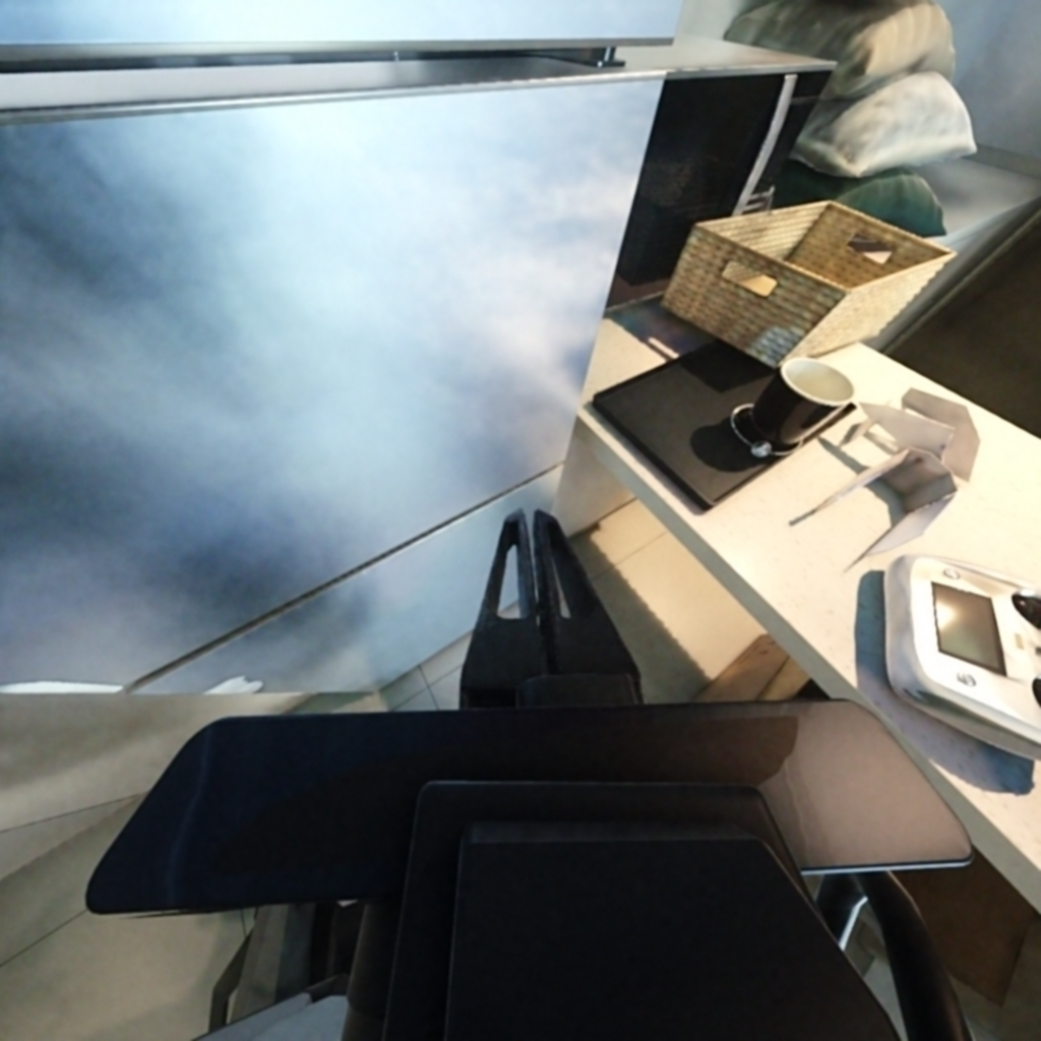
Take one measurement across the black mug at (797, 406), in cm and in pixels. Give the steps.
Actual size ~ 8.6 cm
Opposite edges: (774, 376), (815, 428)
Size in the image = sqrt((815 - 774)**2 + (428 - 376)**2) = 66 px
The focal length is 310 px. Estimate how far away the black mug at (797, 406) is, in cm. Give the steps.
Distance from the camera = focal length * actual size / size in the image = 310 * 8.6 / 66 = 40.4 cm
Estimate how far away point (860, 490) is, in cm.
44.4
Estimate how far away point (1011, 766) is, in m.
0.292
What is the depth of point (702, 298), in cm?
55.9
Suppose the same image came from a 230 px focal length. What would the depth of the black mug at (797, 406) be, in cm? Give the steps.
Distance from the camera = focal length * actual size / size in the image = 230 * 8.6 / 66 = 30.0 cm
